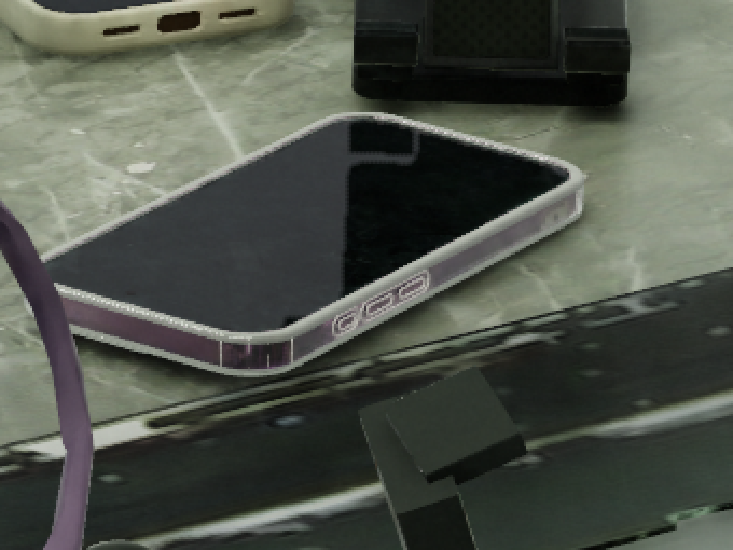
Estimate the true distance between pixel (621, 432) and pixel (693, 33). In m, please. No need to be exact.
about 0.3 metres
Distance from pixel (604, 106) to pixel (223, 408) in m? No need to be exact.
about 0.2 metres
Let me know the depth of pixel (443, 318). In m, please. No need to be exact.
about 2.0 metres
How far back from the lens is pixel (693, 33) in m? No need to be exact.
about 2.2 metres
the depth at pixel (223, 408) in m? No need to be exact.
about 2.0 metres
